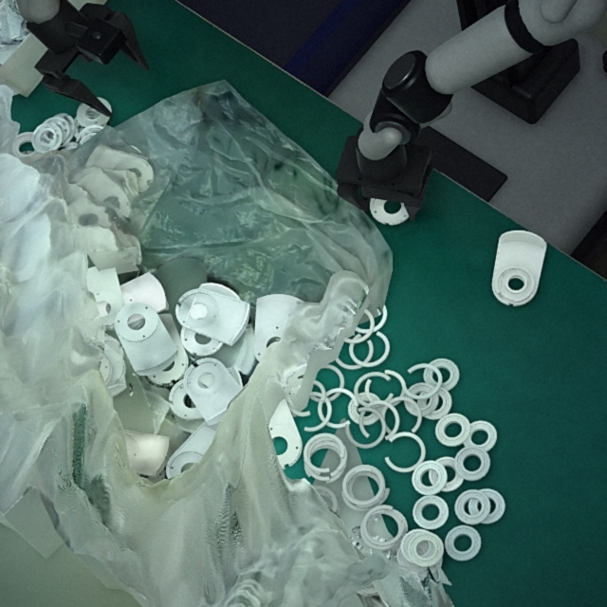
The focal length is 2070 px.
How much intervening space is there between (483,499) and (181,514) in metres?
0.34

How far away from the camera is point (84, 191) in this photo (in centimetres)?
253.3

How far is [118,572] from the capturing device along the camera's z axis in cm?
225.4

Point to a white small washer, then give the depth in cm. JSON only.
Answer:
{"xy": [485, 428], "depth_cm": 238.6}

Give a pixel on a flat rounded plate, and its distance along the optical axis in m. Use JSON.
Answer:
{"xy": [158, 356], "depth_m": 2.467}

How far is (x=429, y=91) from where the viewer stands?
226.5 cm

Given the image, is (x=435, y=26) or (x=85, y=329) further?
(x=435, y=26)

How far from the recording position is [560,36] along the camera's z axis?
2159 millimetres

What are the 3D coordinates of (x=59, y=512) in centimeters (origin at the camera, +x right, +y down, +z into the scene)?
(-26.7, 22.9, 227.1)

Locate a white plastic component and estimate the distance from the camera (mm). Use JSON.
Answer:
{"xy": [524, 249], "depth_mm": 2466}

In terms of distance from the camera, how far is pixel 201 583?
2279 millimetres

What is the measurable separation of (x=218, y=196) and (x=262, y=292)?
14.3cm

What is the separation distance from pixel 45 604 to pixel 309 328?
0.44 m

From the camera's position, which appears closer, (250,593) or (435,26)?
(250,593)

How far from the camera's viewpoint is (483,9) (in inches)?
118.20

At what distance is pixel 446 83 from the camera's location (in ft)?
7.37

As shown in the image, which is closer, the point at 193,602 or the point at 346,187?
the point at 193,602

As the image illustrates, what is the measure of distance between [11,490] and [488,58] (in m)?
0.70

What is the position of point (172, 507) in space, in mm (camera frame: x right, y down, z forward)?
(-145, 226, 2295)

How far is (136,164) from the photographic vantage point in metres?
2.59
